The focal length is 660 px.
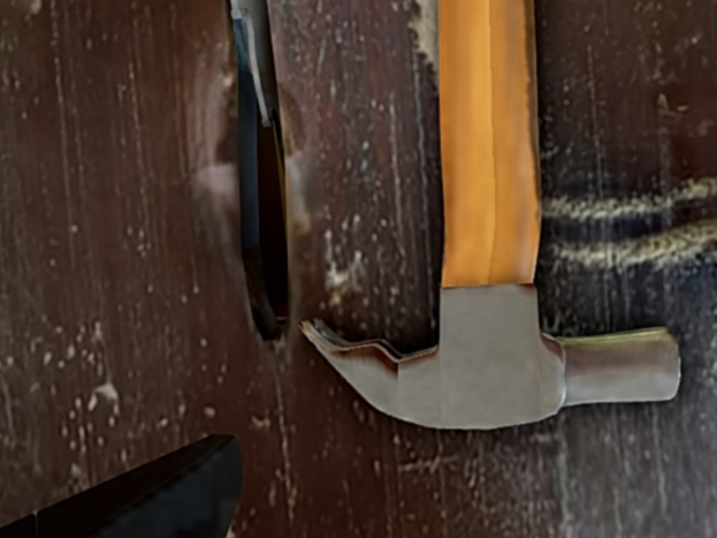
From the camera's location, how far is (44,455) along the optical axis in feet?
0.858

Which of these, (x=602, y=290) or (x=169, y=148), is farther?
(x=169, y=148)

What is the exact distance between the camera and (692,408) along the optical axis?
217mm

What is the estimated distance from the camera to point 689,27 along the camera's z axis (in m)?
0.218

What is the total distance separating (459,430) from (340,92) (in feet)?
0.423

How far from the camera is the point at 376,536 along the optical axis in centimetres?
23.8

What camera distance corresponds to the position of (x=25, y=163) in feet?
0.861

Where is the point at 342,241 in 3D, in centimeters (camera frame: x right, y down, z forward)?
(-0.5, -1.0, 24.0)

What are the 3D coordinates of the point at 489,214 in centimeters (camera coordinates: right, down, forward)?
(4.2, -1.7, 20.8)

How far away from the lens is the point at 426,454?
0.771 ft

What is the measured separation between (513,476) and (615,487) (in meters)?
0.036

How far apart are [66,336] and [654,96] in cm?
23.1

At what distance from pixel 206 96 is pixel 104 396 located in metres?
0.117

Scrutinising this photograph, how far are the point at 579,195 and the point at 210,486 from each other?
17.1 centimetres

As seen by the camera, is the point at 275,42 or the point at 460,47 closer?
the point at 460,47

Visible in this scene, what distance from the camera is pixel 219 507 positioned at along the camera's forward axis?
102 mm

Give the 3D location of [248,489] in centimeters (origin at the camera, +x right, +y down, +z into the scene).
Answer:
(-4.0, 8.1, 24.7)

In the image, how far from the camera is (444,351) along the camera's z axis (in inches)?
8.21

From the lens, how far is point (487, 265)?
20.9cm

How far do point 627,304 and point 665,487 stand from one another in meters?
0.067
